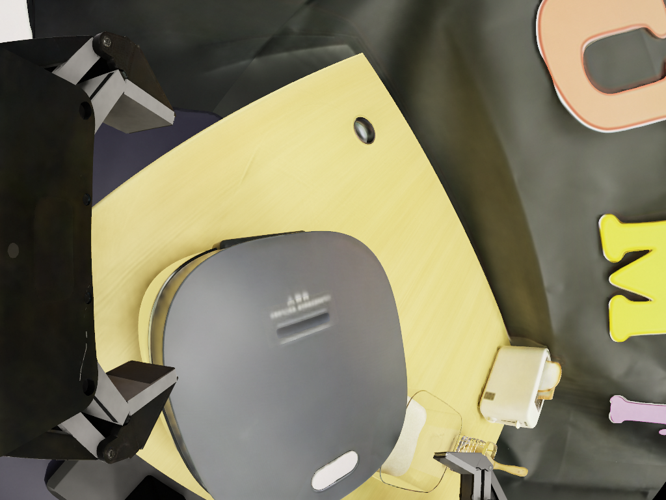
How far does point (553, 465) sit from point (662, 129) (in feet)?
4.009

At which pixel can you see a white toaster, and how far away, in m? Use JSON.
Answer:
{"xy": [514, 380], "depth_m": 0.766}

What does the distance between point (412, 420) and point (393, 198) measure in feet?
1.435

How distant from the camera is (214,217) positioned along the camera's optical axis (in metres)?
0.417

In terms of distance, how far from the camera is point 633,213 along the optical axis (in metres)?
0.494

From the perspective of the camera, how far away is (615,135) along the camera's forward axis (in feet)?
1.508

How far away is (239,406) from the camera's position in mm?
211

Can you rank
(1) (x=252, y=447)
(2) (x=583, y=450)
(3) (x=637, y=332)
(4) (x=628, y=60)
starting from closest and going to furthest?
(1) (x=252, y=447) < (4) (x=628, y=60) < (3) (x=637, y=332) < (2) (x=583, y=450)

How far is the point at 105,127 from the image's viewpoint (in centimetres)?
90.6

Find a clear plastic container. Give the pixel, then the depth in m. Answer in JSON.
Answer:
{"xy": [422, 472], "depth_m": 0.523}

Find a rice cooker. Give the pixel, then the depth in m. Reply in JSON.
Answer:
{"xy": [293, 411], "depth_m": 0.236}

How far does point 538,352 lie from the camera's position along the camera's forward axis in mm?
780

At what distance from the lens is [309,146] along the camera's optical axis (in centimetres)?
52.6

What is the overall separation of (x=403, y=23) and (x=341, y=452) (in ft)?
2.612

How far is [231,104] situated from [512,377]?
1.272 metres

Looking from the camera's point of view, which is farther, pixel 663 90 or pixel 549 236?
pixel 549 236

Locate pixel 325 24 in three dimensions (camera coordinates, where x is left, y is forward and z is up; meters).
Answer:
(0.019, 0.702, 0.570)

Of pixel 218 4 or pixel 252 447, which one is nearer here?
pixel 252 447

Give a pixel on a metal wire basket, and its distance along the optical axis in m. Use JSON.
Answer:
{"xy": [461, 440], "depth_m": 0.699}

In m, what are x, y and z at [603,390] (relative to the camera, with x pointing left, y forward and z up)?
(-0.805, 0.689, -0.417)

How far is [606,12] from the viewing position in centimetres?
32.9
